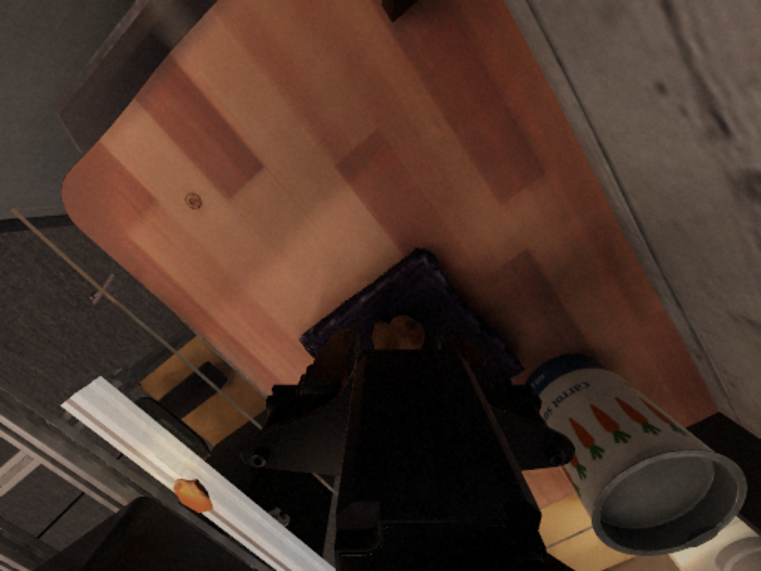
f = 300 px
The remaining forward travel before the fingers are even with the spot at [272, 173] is 1.6 in.
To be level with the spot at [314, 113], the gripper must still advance 1.6 in.
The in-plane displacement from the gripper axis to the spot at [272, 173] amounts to 2.6 in to the left and 3.2 in up.
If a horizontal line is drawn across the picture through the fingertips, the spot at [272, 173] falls above it.
